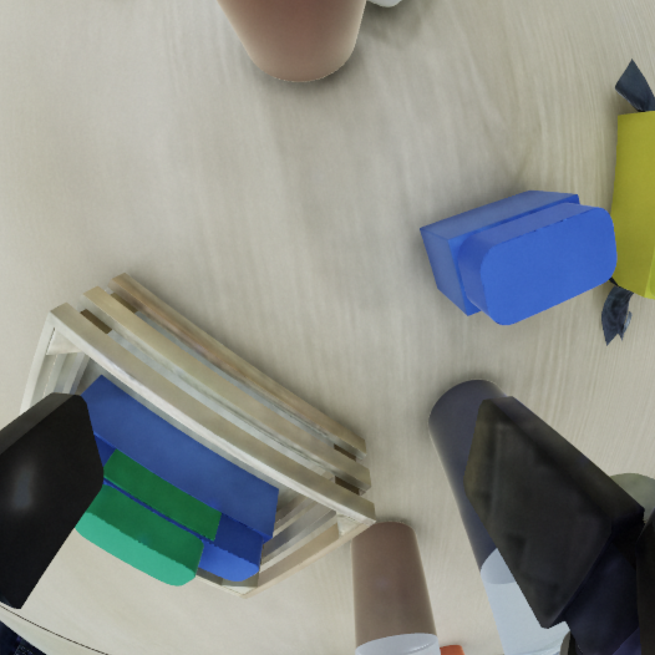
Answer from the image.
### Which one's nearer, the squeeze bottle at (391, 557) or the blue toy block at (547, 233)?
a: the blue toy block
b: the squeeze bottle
a

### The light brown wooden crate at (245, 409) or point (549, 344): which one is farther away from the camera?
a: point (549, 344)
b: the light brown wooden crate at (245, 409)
a

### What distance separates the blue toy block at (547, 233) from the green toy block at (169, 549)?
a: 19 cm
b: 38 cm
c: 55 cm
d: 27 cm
a

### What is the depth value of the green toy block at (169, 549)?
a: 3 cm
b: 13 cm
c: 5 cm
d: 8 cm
b

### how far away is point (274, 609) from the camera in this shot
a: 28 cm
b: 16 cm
a

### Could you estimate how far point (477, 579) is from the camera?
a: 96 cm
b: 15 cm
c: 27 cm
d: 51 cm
c

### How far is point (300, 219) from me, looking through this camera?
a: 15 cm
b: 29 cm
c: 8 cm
a

